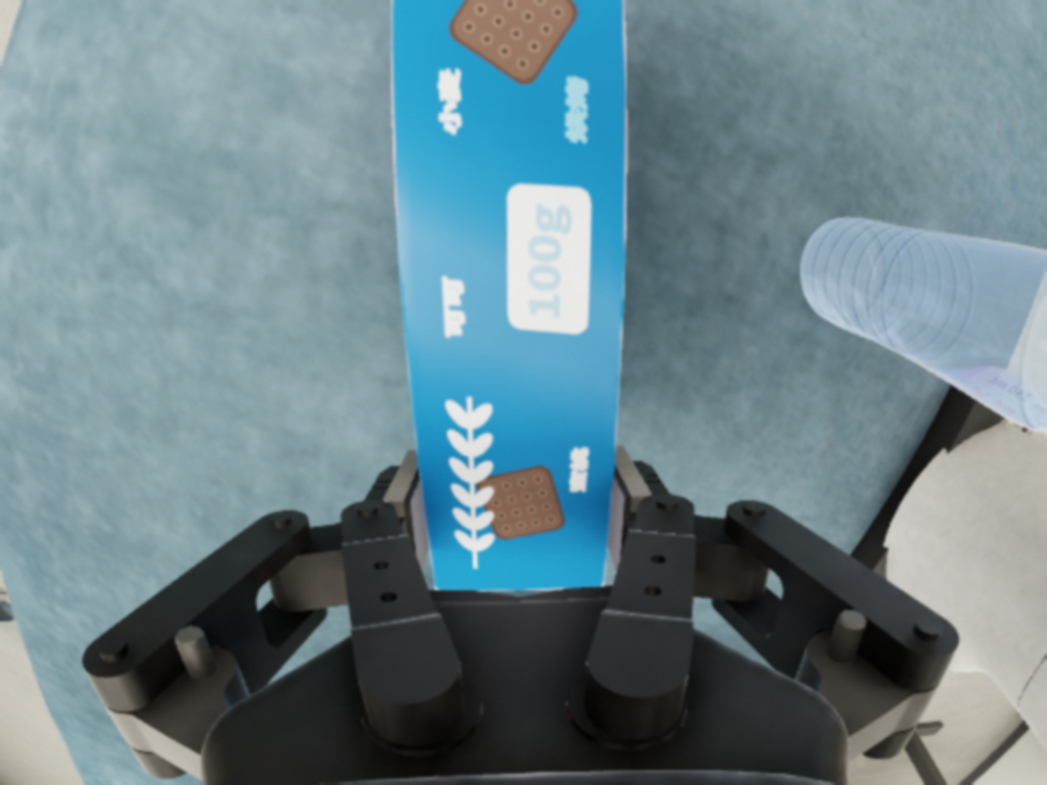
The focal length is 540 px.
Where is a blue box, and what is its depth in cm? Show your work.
Position in the image: (524, 376)
Edges: (401, 295), (624, 295)
Apparent size = 624 − 401 = 223 px
Actual size ≈ 4.8 cm
Depth = focal length × actual size ÷ apparent size = 540 × 4.8 ÷ 223 = 11.6 cm
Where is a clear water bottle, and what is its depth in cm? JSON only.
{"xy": [871, 278], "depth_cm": 18.3}
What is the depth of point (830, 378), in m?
0.268
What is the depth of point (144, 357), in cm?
25.5
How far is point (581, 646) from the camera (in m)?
0.070
